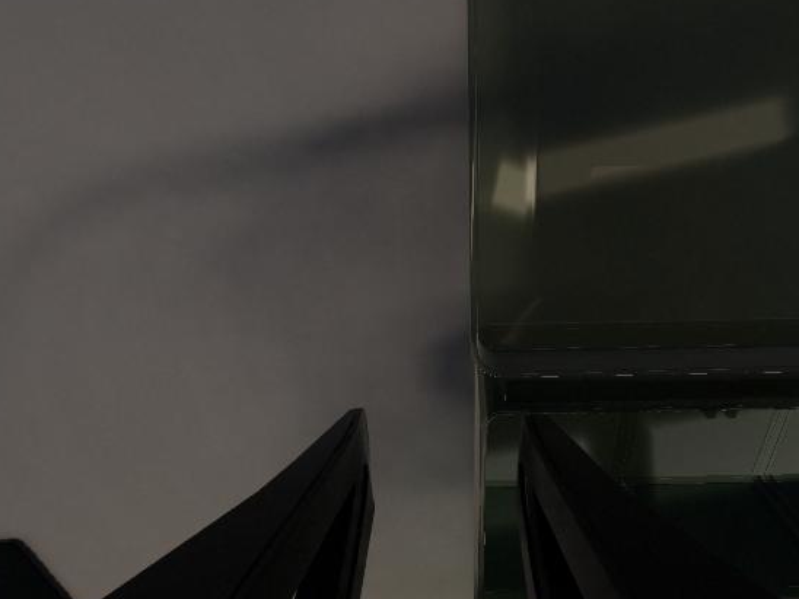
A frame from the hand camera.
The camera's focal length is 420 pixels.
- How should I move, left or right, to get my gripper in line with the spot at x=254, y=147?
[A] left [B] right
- [A] left
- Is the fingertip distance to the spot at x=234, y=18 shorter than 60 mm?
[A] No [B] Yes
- [A] No
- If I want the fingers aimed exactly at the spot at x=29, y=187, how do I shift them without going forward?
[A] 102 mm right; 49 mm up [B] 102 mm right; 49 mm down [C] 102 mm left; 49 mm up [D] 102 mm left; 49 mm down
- [C] 102 mm left; 49 mm up
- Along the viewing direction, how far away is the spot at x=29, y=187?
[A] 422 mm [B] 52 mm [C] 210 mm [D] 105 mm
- [D] 105 mm
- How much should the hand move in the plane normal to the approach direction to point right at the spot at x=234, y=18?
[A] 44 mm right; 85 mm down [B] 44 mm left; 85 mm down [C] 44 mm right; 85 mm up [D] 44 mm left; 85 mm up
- [D] 44 mm left; 85 mm up
